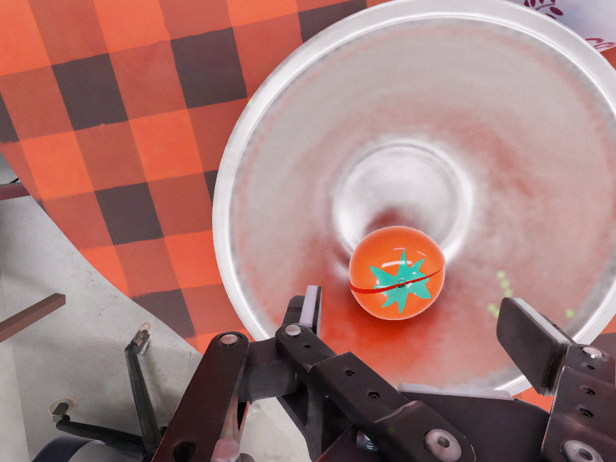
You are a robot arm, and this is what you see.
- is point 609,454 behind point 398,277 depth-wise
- nope
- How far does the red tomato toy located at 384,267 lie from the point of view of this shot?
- 19.0 centimetres
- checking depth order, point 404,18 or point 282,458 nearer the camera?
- point 404,18
